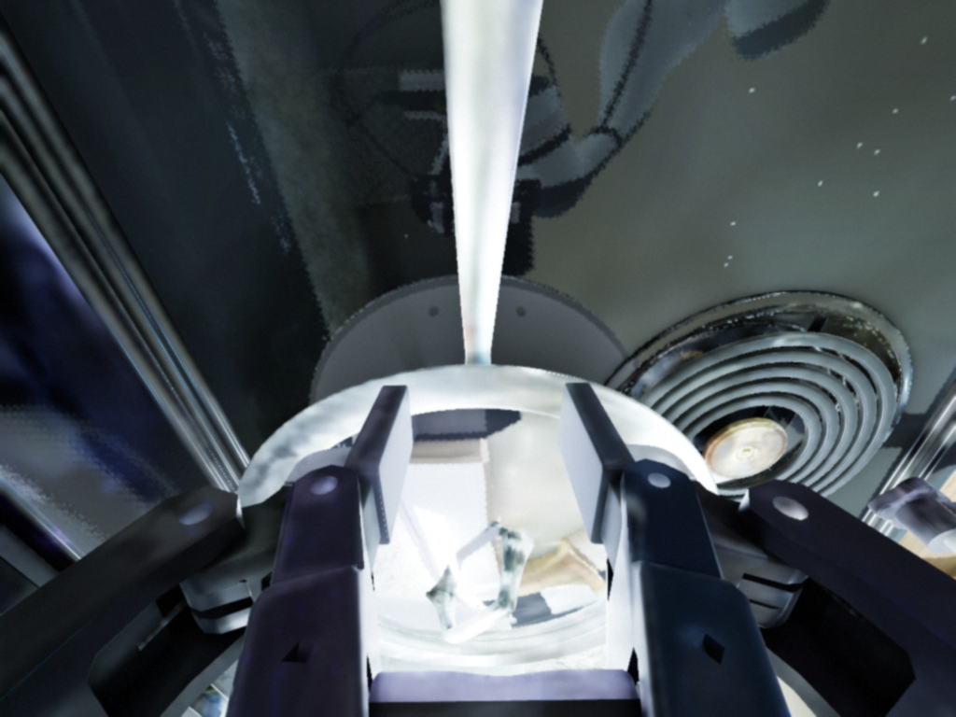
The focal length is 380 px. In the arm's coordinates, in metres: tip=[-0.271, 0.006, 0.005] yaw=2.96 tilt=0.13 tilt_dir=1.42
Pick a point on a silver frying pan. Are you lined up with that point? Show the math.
Silver frying pan: at (477, 82)
Where the gripper would land: (482, 321)
Gap right in the image ≈ -0.003 m
Gap up in the image ≈ 0.082 m
Image right, in the arm's axes = (cos(yaw), sin(yaw)) = (cos(2.96), sin(2.96)) = (-0.984, 0.181)
Image up, in the arm's axes = (-sin(yaw), cos(yaw)) = (-0.181, -0.984)
Move = gap right × image right + gap up × image up = -0.003 × (-0.984, 0.181) + 0.082 × (-0.181, -0.984) = (-0.012, -0.081) m
Goal = tip + move = (-0.271, 0.006) + (-0.012, -0.081) = (-0.283, -0.075) m
Length of the move = √((-0.012)² + (-0.081)²) = 0.082 m
Lined up (within 0.02 m)? 0.082 ≥ 0.02, so no
